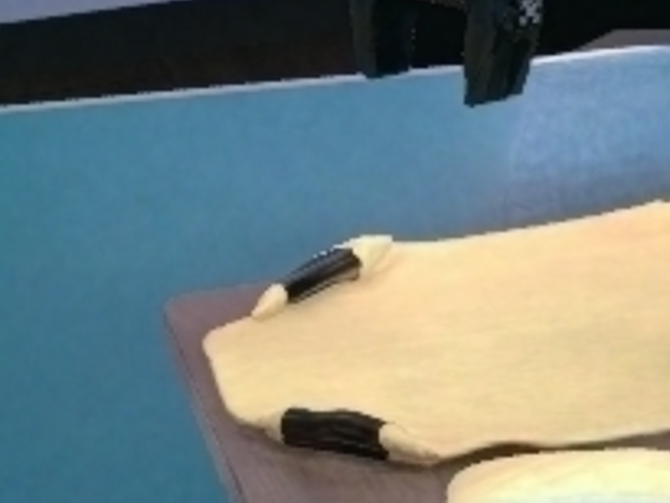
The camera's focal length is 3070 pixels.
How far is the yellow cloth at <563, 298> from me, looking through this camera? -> Around 1.32m
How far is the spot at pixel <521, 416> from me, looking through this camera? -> Around 1.17m
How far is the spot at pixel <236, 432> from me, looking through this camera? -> Around 1.20m
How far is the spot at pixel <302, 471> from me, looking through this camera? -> Around 1.15m
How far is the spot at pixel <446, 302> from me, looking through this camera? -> Around 1.33m
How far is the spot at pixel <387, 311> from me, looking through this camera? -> Around 1.33m
